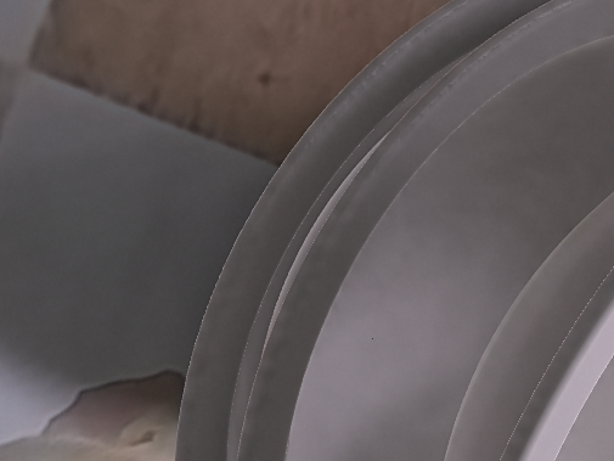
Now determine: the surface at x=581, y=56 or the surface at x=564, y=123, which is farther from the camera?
surface at x=564, y=123

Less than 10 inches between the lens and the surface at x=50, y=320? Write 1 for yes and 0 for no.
1

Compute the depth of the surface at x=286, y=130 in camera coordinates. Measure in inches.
6.8

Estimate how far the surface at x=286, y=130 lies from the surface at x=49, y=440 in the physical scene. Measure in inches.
2.6

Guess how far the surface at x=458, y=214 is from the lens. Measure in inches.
7.1

